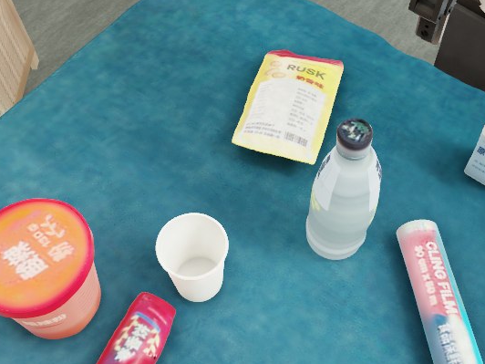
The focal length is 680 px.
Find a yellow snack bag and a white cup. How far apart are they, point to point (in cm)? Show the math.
Yellow snack bag: at (270, 110), depth ~ 80.2 cm
White cup: at (184, 254), depth ~ 73.2 cm
Offset in the image plane ~ 18.5 cm
Depth offset = 80.2 - 73.2 = 7.0 cm
Distance = sqrt(offset in the image plane**2 + depth offset**2) = sqrt(18.5**2 + 7.0**2) = 19.8 cm
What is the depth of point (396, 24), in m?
1.957
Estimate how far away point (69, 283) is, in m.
0.613
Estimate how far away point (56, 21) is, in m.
2.016
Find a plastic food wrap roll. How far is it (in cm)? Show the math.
Position in the image: (426, 278)
Opposite edges: (422, 322), (464, 309)
Span in pixels = sqrt((464 - 422)**2 + (322 - 309)**2) = 44 px
Actual span ~ 4.3 cm
Distance from the camera = focal length * actual span / span in pixels = 680 * 4.3 / 44 = 66.5 cm
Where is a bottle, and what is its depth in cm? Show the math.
Position in the image: (335, 198)
Opposite edges: (311, 196), (376, 207)
Span in pixels = sqrt((376 - 311)**2 + (207 - 196)**2) = 66 px
Actual span ~ 6.4 cm
Distance from the camera = focal length * actual span / span in pixels = 680 * 6.4 / 66 = 65.9 cm
